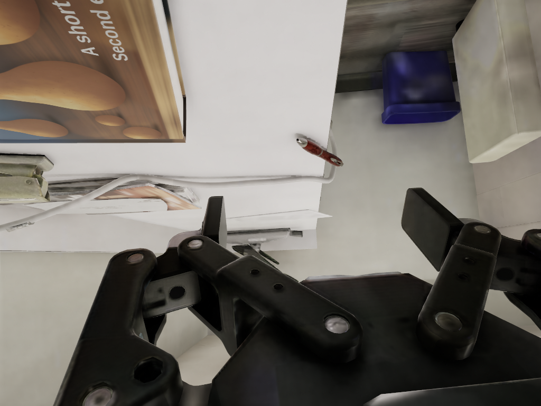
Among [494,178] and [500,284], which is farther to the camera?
[494,178]

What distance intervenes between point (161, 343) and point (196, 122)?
1155 mm

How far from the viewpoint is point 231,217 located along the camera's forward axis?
1.101 metres

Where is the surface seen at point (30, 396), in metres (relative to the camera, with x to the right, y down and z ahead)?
(-0.480, 0.388, 0.677)

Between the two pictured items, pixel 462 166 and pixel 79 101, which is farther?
pixel 462 166

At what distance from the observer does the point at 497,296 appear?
1665 millimetres

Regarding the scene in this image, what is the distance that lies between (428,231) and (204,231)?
0.304ft

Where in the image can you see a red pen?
(304,142)

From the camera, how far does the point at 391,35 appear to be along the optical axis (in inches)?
62.64

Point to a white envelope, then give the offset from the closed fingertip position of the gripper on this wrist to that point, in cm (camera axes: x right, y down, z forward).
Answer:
(143,206), offset (-26.4, 1.0, 47.4)

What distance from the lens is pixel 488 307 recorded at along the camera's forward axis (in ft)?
5.454

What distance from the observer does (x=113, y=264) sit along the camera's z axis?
0.103 metres

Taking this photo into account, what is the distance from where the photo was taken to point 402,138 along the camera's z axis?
183.8cm

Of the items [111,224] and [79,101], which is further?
[111,224]

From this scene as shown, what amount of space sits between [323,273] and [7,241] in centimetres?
142.3

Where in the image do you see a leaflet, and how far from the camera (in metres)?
(72,184), 0.540 metres

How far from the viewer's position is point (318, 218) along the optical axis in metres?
1.828

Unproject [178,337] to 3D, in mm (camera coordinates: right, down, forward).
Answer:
(-385, 562, 1413)

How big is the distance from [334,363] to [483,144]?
1.531 metres

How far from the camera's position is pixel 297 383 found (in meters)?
0.070

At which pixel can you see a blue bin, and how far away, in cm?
(405, 89), 167.8 cm
